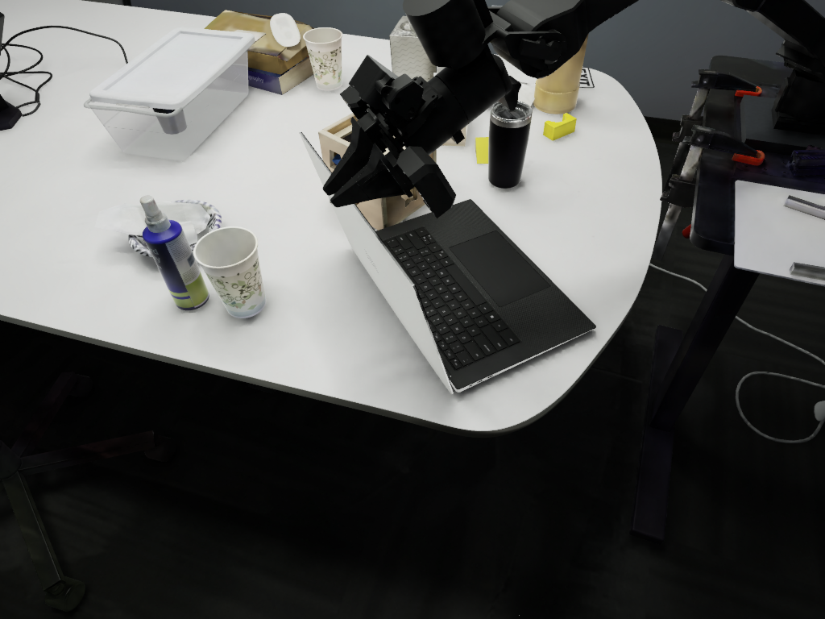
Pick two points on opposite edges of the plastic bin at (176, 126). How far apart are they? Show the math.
Real span ≈ 31.9 cm
Edge pixels: (112, 137), (248, 93)
Span in the image = √((248 - 112)² + (137 - 93)²) = 143 px
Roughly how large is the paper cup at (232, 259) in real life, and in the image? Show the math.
Real span ≈ 13.4 cm
Edge pixels: (214, 229), (263, 308)
Span in the image = √((263 - 214)² + (308 - 229)²) = 93 px
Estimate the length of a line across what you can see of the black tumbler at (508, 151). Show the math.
Real span ≈ 6.6 cm
Edge pixels: (488, 150), (526, 152)
Span in the image = √((526 - 488)² + (152 - 150)²) = 38 px
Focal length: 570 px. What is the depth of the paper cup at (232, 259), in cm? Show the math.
Distance = focal length · real span / span in the image = 570 · 13.4 / 93 = 82.1 cm
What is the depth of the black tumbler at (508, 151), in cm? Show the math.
Distance = focal length · real span / span in the image = 570 · 6.6 / 38 = 99.0 cm
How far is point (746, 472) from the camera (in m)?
1.406
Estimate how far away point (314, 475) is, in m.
1.435
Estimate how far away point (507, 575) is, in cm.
125.9
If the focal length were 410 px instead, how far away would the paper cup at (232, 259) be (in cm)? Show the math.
Distance = focal length · real span / span in the image = 410 · 13.4 / 93 = 59.1 cm
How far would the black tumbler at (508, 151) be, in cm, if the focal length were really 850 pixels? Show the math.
Distance = focal length · real span / span in the image = 850 · 6.6 / 38 = 147.6 cm
